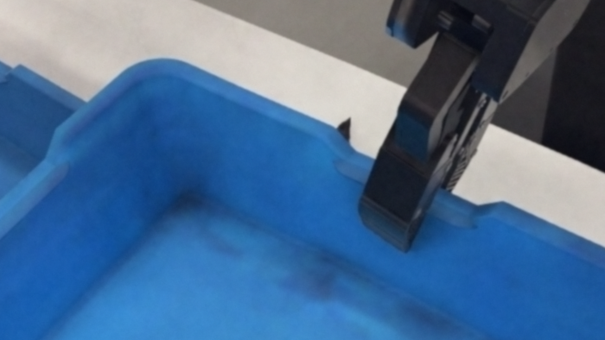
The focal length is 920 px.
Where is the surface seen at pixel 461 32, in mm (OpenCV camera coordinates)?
(62, -54, 358)

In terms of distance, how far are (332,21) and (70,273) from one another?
1.539 m

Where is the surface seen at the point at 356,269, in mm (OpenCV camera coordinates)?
(28, 52, 476)

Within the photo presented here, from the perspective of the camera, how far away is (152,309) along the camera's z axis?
1.553 feet

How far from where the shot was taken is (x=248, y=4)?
79.05 inches

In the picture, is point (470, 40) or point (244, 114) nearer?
point (470, 40)

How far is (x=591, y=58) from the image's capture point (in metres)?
1.102

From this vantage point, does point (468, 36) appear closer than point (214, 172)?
Yes

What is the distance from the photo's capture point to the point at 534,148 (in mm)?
678

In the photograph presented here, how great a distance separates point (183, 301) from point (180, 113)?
0.323 feet

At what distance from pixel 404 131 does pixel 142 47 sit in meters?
0.461

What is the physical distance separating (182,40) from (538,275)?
46.0 cm

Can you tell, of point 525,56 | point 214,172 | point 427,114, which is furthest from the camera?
point 214,172

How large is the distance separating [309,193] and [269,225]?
0.144 feet

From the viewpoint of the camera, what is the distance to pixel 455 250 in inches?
16.84

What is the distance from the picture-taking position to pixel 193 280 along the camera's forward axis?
1.585ft

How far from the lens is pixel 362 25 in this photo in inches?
76.27

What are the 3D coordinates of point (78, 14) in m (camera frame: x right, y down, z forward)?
(-0.195, -0.136, 0.816)

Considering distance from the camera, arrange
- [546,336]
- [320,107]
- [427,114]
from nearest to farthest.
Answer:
[427,114], [546,336], [320,107]

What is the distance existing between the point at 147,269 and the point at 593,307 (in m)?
0.230

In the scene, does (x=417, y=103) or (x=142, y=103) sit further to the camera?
(x=142, y=103)

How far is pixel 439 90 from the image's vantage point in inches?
13.48

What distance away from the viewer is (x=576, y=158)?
123.7 centimetres
